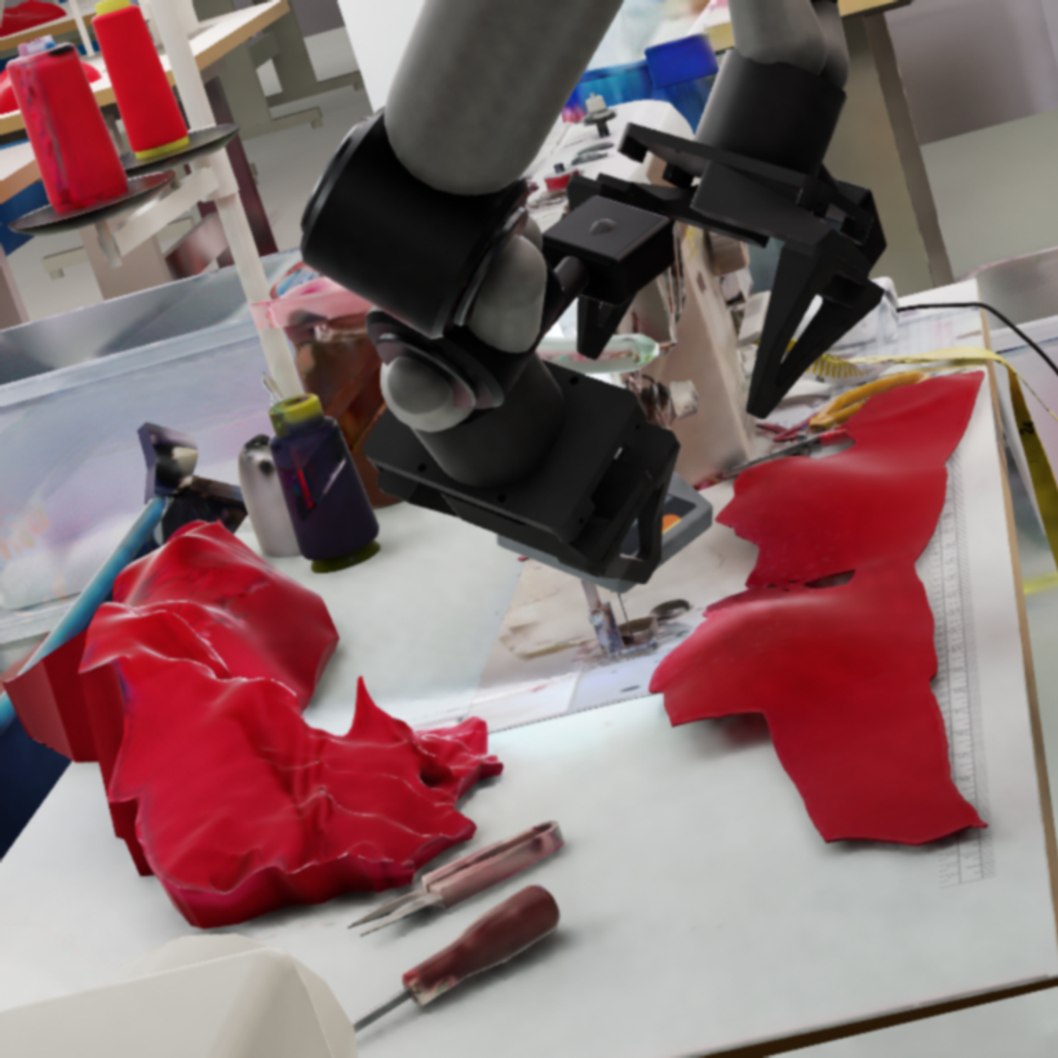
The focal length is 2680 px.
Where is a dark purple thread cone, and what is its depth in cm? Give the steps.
Position in the image: (321, 491)
Endpoints: (292, 396), (348, 567)
Size in pixels = √((348 − 292)² + (567 − 396)²) = 180 px
Real size ≈ 11.7 cm
Depth = focal length × real size ÷ size in pixels = 2680 × 11.7 ÷ 180 = 174.2 cm
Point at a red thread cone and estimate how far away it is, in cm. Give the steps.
Position in the image: (120, 30)
Endpoints: (111, 84), (162, 67)
Size in pixels = √((162 − 111)² + (84 − 67)²) = 54 px
Real size ≈ 3.6 cm
Depth = focal length × real size ÷ size in pixels = 2680 × 3.6 ÷ 54 = 178.7 cm
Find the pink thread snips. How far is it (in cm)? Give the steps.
Position in the image: (467, 871)
Endpoints: (381, 919), (560, 829)
Size in pixels = √((560 − 381)² + (919 − 829)²) = 200 px
Real size ≈ 9.1 cm
Depth = focal length × real size ÷ size in pixels = 2680 × 9.1 ÷ 200 = 121.9 cm
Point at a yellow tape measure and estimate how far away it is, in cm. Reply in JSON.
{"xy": [1053, 502], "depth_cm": 181.2}
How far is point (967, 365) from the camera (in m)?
1.79
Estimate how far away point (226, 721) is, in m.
1.33
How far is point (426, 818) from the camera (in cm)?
127.0
